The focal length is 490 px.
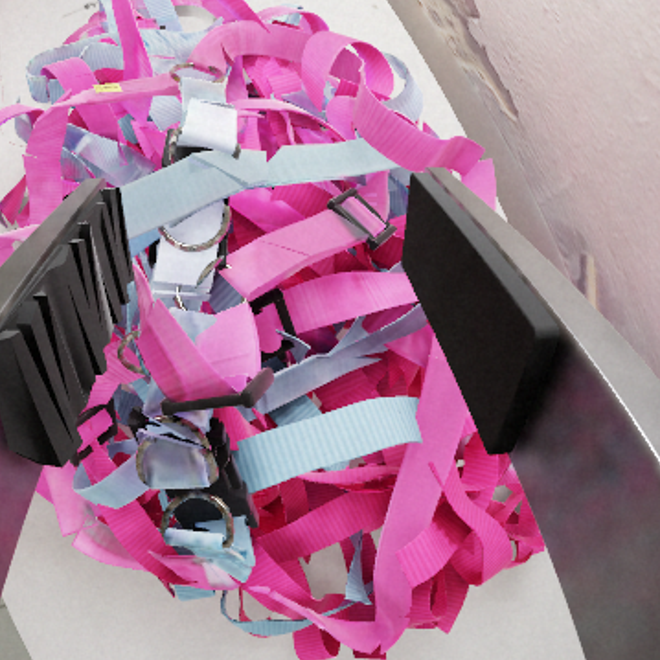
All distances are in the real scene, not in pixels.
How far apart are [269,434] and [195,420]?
37 mm

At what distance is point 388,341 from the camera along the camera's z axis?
216 millimetres

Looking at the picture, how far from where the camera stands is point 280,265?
163 mm

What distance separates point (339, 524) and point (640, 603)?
0.652 feet

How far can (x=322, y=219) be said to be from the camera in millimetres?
186

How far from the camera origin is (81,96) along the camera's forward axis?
0.566ft

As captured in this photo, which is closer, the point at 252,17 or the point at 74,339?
the point at 74,339

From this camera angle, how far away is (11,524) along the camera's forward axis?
4.1 centimetres

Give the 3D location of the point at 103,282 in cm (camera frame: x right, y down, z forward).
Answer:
(-3.5, -0.7, 6.9)

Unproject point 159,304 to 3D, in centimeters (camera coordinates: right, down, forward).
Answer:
(-4.7, -0.7, 12.9)

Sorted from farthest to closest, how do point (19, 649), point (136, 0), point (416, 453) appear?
point (19, 649), point (136, 0), point (416, 453)

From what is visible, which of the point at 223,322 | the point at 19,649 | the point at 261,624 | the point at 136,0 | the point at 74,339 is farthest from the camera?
the point at 19,649

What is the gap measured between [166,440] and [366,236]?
107 mm

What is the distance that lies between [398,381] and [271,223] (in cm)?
10.0

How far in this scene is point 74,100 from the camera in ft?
0.551

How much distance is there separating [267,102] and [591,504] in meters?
0.204

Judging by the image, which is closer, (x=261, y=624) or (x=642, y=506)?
(x=642, y=506)

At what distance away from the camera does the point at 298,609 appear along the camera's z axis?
0.190 metres

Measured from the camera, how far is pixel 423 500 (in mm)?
188

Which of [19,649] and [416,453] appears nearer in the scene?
[416,453]

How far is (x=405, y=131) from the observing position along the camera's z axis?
7.26 inches

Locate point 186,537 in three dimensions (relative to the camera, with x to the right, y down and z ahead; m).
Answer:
(-0.044, 0.067, 0.141)

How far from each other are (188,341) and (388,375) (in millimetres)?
136
